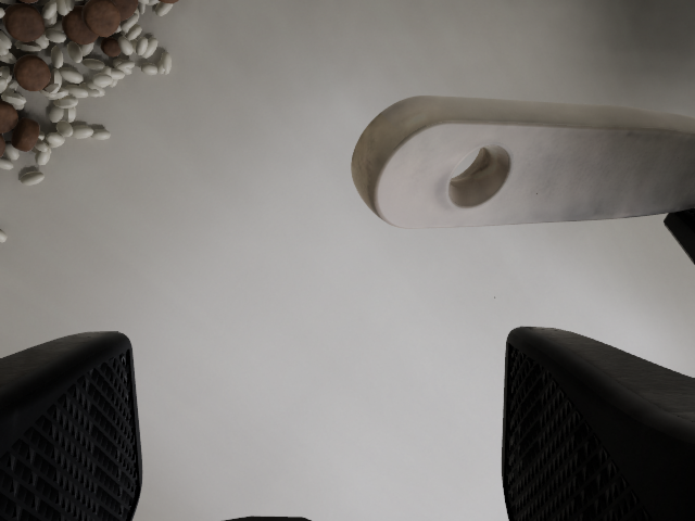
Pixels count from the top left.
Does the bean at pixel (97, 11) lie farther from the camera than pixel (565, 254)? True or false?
False

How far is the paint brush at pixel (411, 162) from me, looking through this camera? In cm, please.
14.3 centimetres

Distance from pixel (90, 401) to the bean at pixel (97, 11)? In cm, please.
10.7 centimetres

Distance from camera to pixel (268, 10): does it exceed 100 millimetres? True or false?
True

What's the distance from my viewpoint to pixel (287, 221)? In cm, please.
22.5 centimetres

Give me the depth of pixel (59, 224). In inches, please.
7.6 inches

